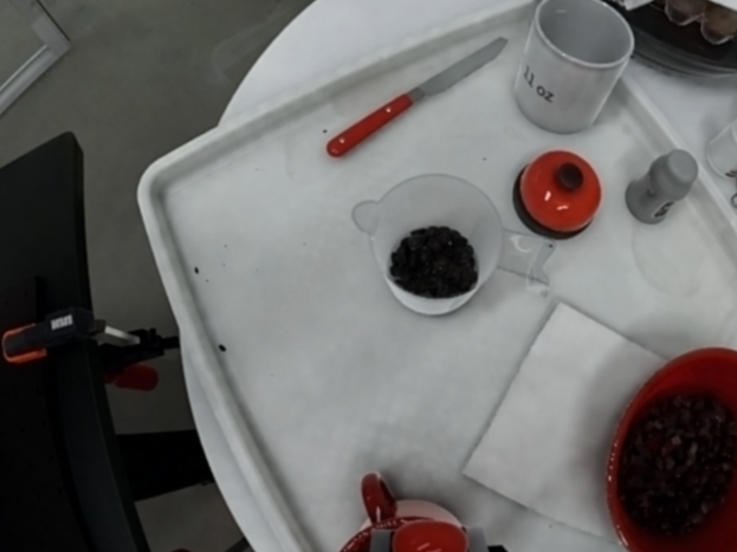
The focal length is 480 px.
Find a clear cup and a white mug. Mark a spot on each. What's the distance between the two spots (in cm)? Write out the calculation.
Clear cup: at (443, 207), depth: about 33.3 cm
White mug: at (586, 45), depth: about 38.0 cm
Gap across the image: about 20.3 cm
Depth gap = 38.0 - 33.3 = 4.7 cm
Distance = sqrt(gap across the image^2 + depth gap^2) = sqrt(20.3^2 + 4.7^2) = 20.8 cm
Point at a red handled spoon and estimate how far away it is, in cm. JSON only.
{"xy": [418, 551], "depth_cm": 8.8}
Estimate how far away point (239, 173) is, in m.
0.393
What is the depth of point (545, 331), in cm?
33.8
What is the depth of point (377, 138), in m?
0.401
